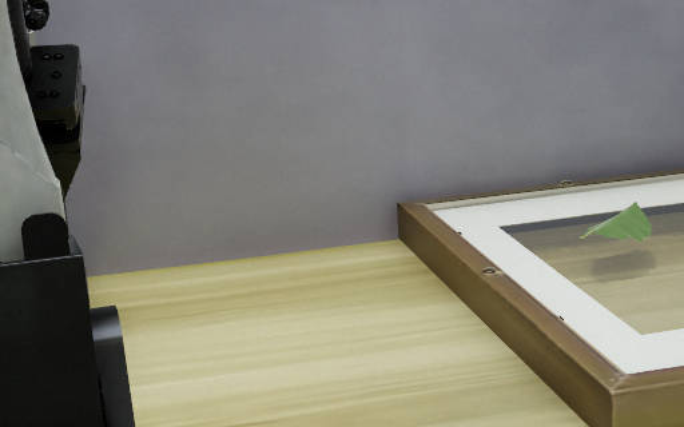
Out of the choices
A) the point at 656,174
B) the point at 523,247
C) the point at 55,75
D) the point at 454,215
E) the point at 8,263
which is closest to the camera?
the point at 8,263

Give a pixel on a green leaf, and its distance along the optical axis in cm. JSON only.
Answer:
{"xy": [628, 220], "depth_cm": 76.1}

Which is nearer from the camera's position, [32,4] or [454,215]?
[32,4]

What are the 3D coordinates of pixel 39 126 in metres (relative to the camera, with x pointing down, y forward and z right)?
(-0.046, 0.642, -0.157)

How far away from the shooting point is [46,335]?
0.298 metres

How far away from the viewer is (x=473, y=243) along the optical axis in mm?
758

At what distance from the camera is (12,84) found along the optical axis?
30.1 cm

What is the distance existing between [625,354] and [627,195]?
27.5 centimetres

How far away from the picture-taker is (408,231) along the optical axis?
0.822m

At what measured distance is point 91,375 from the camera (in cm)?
30.1

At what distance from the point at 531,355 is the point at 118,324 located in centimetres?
33.9

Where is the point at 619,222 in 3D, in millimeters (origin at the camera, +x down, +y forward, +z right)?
(5, 754, 169)

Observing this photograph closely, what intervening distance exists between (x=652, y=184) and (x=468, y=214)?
14.1 centimetres

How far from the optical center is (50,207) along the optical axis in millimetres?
303

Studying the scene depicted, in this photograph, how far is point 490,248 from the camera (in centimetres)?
74.6

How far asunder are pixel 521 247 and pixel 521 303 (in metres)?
0.109

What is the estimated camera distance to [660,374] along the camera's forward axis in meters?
0.546

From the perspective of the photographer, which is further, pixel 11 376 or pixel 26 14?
pixel 26 14
